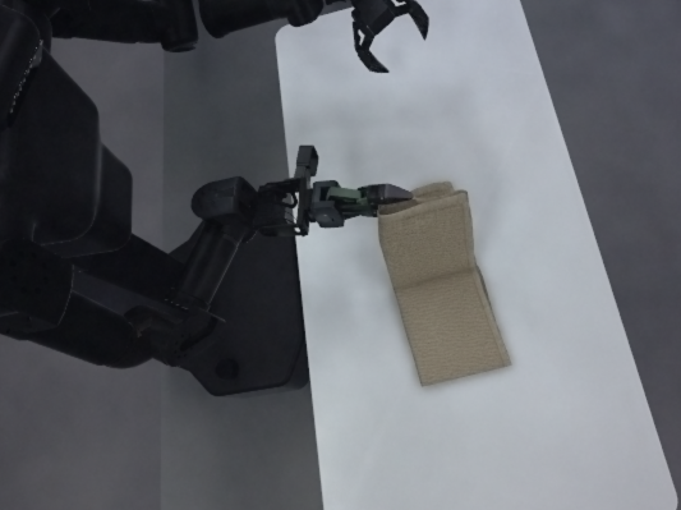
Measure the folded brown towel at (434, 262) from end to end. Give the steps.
True span ~ 39.0 cm
Opposite edges: (415, 189), (464, 376)
Span in pixels = sqrt((464 - 415)**2 + (376 - 189)**2) = 193 px
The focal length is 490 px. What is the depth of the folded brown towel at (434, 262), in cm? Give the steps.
Depth = focal length * true span / span in pixels = 490 * 39.0 / 193 = 99.0 cm
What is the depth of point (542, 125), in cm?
104.3
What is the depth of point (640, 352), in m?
1.581
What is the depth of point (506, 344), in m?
0.929
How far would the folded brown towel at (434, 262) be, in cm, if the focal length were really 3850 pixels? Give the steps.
Depth = focal length * true span / span in pixels = 3850 * 39.0 / 193 = 778.0 cm
